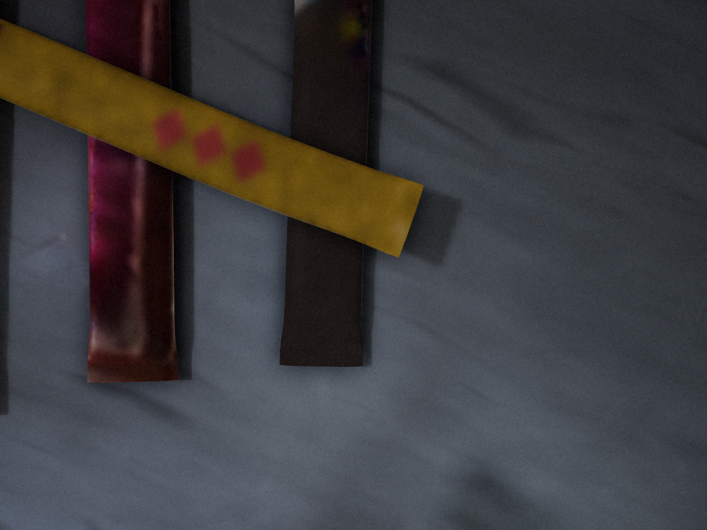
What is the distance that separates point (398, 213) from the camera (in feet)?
0.599

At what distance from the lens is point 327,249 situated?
0.195 metres

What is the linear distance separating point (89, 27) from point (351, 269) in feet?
0.301

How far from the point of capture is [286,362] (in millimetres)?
199

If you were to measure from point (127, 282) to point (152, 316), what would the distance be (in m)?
0.011

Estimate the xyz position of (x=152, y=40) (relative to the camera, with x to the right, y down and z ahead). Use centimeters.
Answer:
(-5.1, -5.8, 19.4)

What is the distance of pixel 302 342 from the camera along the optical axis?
0.198 m

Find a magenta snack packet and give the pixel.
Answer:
[129,184]

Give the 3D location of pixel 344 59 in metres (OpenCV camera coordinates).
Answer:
(-0.002, -0.054, 0.196)

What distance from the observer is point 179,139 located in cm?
17.8

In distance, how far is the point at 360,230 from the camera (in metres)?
0.180

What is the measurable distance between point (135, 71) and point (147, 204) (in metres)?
0.034

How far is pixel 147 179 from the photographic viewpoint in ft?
0.633

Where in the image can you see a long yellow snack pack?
(81, 82)

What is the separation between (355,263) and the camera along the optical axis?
196 mm

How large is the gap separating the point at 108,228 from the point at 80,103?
0.032 meters
